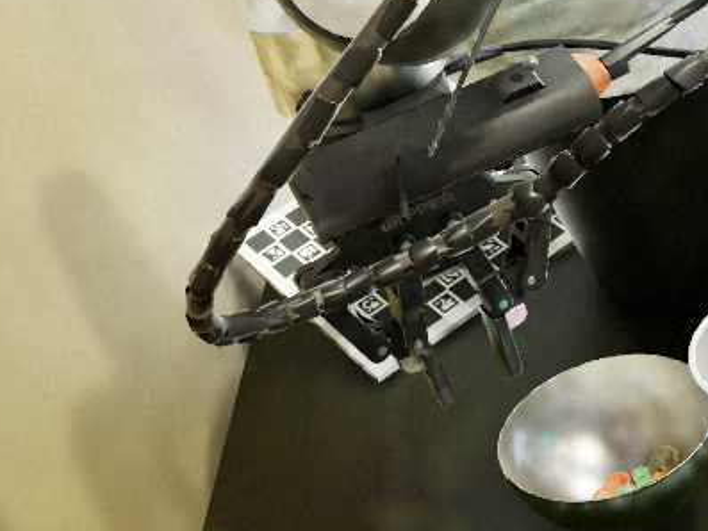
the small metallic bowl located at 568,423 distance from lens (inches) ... 34
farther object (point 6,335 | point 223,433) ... point 223,433
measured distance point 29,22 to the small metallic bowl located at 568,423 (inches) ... 17
